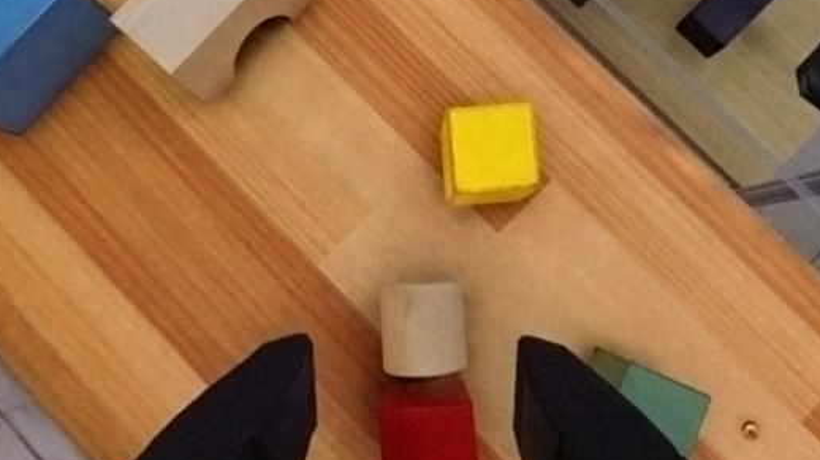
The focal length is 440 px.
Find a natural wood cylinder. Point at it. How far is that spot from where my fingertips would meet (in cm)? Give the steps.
Where the fingertips would meet: pixel (413, 378), depth ≈ 10.9 cm
Natural wood cylinder: pixel (431, 345), depth ≈ 14.1 cm
Forward = object depth - fingertip depth = 14.1 - 10.9 = 3.2 cm
Right of the fingertips ≈ 0.5 cm
Down from the fingertips ≈ 0.0 cm
Total distance = sqrt(forward^2 + right^2 + down^2) = sqrt(3.2^2 + 0.5^2 + 0.0^2) = 3.2 cm
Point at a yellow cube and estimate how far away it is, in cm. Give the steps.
Position in the image: (502, 144)
Opposite edges: (485, 105), (493, 202)
Apparent size = sqrt((493 - 485)^2 + (202 - 105)^2) = 97 px
True size ≈ 3.4 cm
Depth = focal length * true size / apparent size = 440 * 3.4 / 97 = 15.4 cm
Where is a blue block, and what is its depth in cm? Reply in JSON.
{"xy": [22, 43], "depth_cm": 15.1}
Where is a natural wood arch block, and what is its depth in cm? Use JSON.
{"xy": [214, 11], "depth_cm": 15.0}
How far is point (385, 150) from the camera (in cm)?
17.6
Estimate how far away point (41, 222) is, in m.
0.17
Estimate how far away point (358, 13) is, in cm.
18.1
